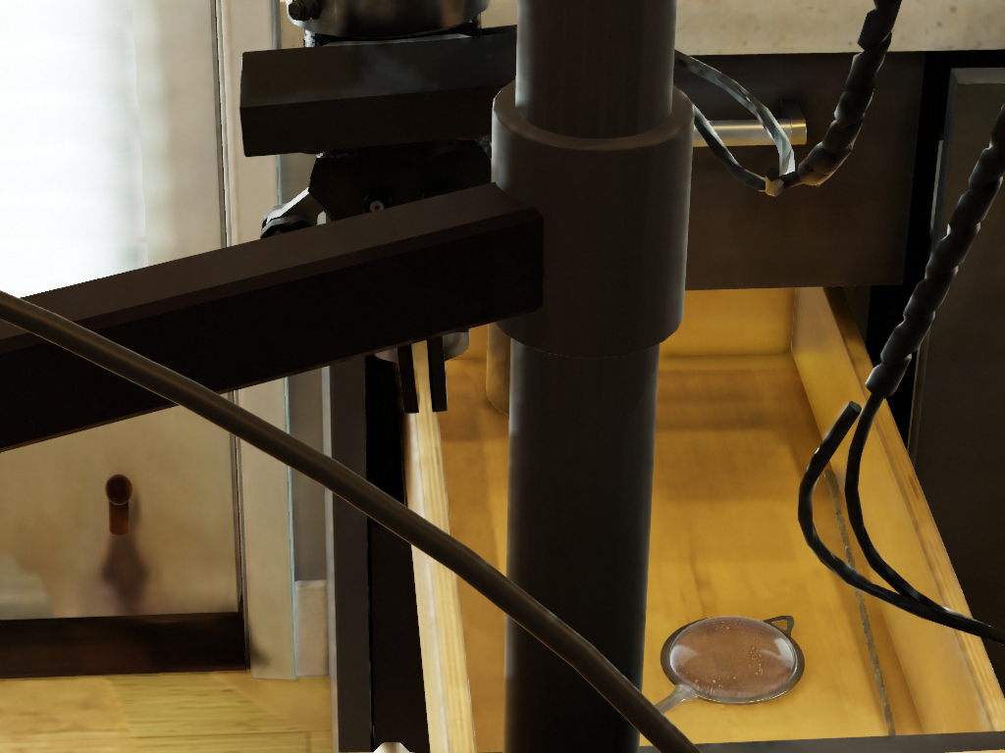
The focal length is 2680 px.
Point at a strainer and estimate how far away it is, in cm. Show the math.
Position in the image: (758, 651)
Opposite edges: (661, 667), (802, 653)
Apparent span = √((802 - 661)² + (667 - 653)²) = 142 px
Real span ≈ 7.7 cm
Distance from the camera = focal length × real span / apparent span = 2680 × 7.7 / 142 = 145.3 cm
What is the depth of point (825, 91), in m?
1.496
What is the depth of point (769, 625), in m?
1.461
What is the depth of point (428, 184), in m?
1.141
